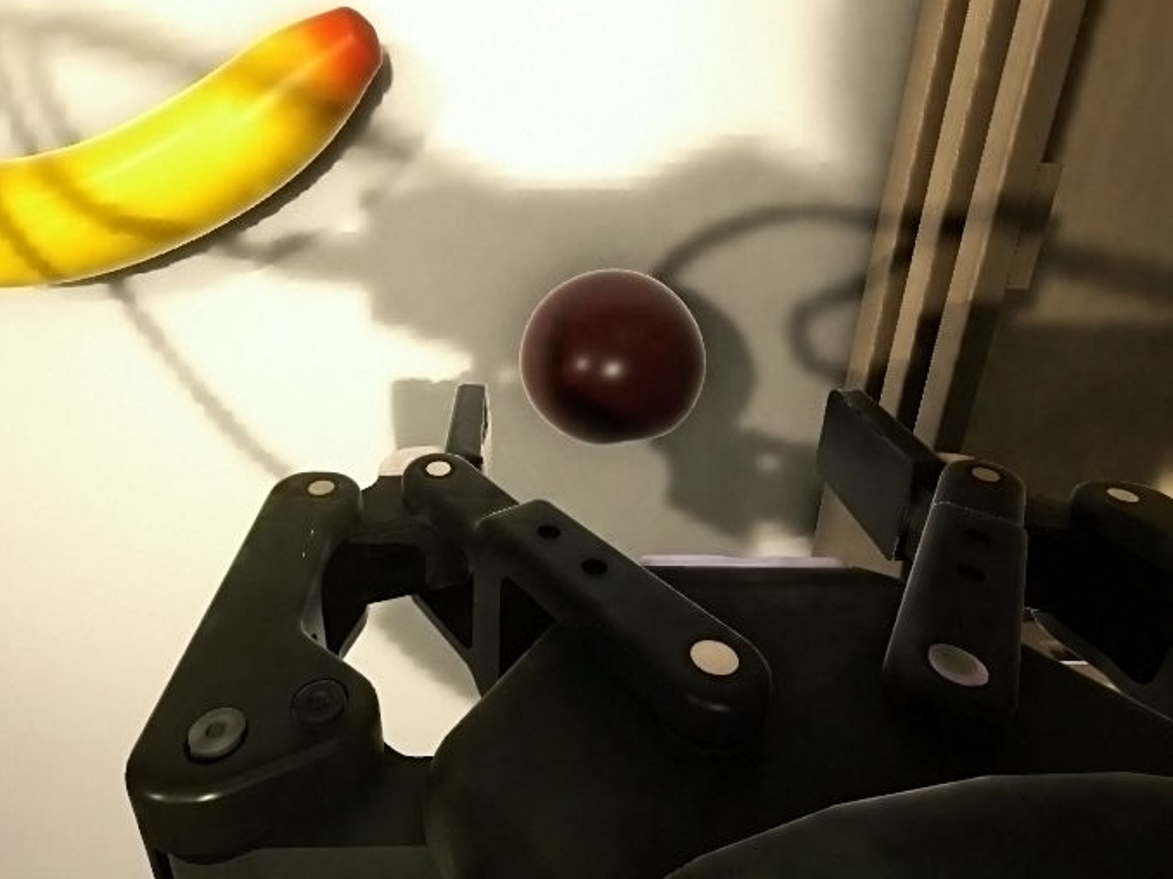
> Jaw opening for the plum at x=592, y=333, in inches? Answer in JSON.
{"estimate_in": 2.1}
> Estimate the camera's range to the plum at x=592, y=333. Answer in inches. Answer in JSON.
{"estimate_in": 7.4}
